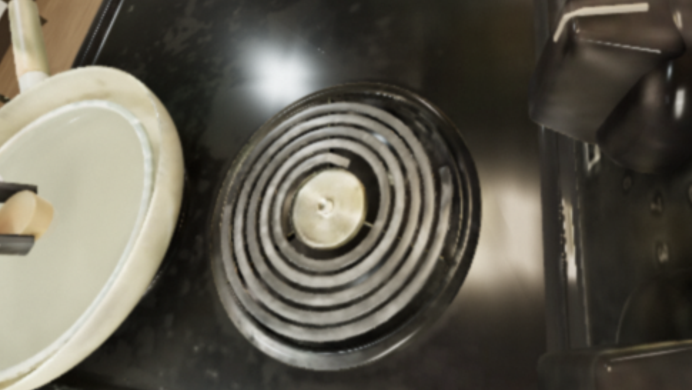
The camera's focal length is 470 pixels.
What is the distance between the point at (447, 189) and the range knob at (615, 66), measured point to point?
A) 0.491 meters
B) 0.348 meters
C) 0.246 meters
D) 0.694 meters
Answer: C
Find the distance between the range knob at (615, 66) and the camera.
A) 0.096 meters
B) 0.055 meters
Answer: A
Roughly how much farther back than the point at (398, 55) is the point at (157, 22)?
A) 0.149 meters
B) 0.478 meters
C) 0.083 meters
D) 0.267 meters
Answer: A
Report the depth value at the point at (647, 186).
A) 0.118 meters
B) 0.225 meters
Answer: A
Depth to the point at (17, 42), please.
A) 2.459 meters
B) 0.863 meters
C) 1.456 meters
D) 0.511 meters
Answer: D
